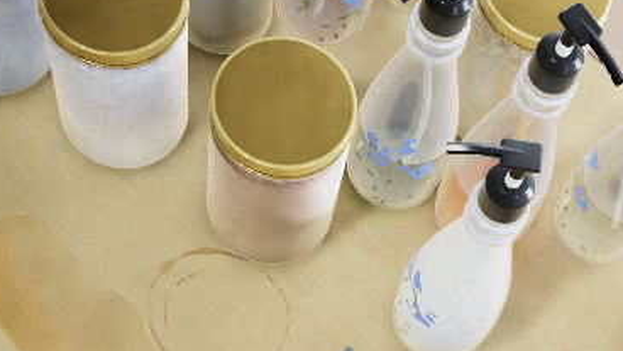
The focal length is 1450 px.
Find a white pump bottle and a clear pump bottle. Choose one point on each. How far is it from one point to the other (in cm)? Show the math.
White pump bottle: pixel (459, 258), depth ≈ 88.4 cm
Clear pump bottle: pixel (403, 109), depth ≈ 92.7 cm
Gap across the image ≈ 10.5 cm
Depth gap = 92.7 - 88.4 = 4.3 cm
Distance = √(gap across the image² + depth gap²) = √(10.5² + 4.3²) = 11.3 cm
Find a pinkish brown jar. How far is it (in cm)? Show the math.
Location: (256, 236)
Edge pixels: (208, 190), (333, 210)
Apparent size = √((333 - 208)² + (210 - 190)²) = 127 px
True size ≈ 8.4 cm
Distance = focal length · true size / apparent size = 1450 · 8.4 / 127 = 95.9 cm
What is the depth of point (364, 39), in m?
1.096
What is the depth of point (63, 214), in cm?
101.5
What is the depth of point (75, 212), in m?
1.017
